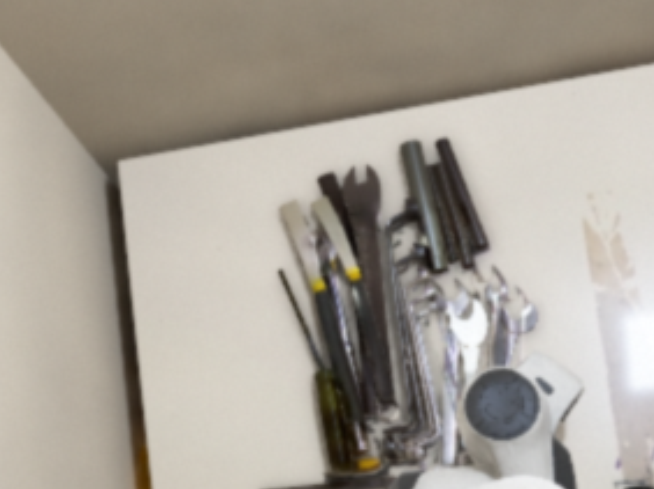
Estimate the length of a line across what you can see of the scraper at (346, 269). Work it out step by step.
Physical size ≈ 25.3 cm
Opposite edges: (322, 199), (392, 398)
Apparent size = √((392 − 322)² + (398 − 199)²) = 211 px
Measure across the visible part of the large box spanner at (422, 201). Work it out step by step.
Physical size ≈ 16.3 cm
Opposite edges: (409, 141), (438, 272)
Apparent size = √((438 − 409)² + (272 − 141)²) = 134 px
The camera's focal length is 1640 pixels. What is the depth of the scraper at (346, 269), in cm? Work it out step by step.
Depth = focal length × physical size ÷ apparent size = 1640 × 25.3 ÷ 211 = 196.6 cm
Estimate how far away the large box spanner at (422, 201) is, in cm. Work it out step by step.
Depth = focal length × physical size ÷ apparent size = 1640 × 16.3 ÷ 134 = 199.5 cm
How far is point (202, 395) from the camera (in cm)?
190.1
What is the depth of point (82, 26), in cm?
167.0
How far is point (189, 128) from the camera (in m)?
1.968
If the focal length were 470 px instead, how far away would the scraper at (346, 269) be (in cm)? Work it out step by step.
Depth = focal length × physical size ÷ apparent size = 470 × 25.3 ÷ 211 = 56.4 cm
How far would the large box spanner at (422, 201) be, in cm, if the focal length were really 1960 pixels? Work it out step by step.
Depth = focal length × physical size ÷ apparent size = 1960 × 16.3 ÷ 134 = 238.4 cm
